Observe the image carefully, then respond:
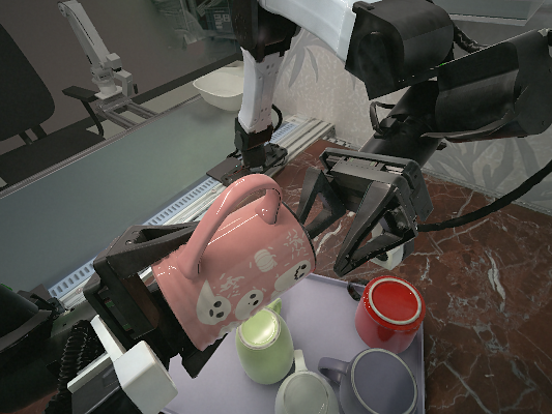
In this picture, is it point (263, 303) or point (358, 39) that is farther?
point (358, 39)

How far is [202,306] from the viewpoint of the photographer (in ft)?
0.660

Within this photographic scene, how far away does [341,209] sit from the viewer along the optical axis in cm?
30.8

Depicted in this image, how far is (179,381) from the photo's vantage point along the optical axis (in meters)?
0.426

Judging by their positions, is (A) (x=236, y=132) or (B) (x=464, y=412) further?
(A) (x=236, y=132)

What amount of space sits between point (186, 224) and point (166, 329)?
0.100m

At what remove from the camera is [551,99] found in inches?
8.38

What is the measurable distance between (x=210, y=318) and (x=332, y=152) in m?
0.187

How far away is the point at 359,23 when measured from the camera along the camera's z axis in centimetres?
26.6

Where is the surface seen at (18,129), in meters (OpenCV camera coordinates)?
(-1.374, -0.411, 1.498)

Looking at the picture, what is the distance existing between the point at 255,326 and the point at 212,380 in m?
0.130

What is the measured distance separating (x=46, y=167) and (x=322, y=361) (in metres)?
1.636

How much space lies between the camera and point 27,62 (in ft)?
4.822

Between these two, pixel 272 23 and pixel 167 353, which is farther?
pixel 272 23

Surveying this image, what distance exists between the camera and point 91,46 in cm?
93.6

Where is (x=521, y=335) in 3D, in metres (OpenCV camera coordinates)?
(0.374, 0.196, 0.437)

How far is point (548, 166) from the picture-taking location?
0.849ft
